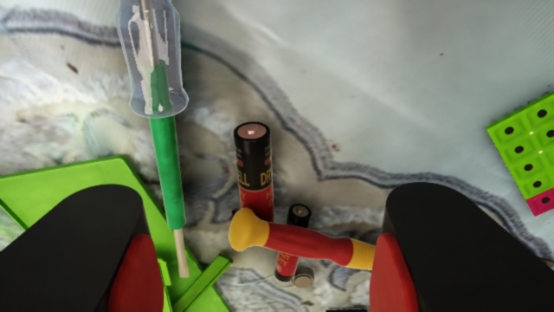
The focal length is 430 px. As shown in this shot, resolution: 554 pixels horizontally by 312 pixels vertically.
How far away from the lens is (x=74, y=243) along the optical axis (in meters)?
0.11

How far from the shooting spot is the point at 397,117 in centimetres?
16.7

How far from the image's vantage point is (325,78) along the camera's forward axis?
6.21 inches

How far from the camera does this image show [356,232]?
203mm

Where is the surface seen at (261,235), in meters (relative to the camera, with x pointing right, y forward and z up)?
(-0.006, 0.170, -0.031)

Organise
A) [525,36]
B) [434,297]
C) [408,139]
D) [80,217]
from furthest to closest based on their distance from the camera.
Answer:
[408,139], [525,36], [80,217], [434,297]

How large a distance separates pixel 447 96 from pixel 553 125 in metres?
0.04

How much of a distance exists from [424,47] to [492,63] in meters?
0.03

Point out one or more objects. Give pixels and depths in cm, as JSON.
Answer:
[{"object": "red black battery", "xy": [254, 197], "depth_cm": 17.2}, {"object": "green strip", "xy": [186, 301], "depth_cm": 22.4}, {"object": "clear blue green screwdriver", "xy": [148, 58], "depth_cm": 13.3}]

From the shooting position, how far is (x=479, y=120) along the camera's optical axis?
168 mm

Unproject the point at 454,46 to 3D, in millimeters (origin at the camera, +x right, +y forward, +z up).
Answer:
(62, 151, 38)

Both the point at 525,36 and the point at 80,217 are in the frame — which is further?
the point at 525,36

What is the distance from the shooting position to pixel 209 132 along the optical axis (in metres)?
0.17

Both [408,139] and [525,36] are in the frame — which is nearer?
[525,36]

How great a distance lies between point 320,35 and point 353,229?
9.5 cm

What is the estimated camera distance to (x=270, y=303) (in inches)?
9.21

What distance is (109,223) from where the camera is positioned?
116mm
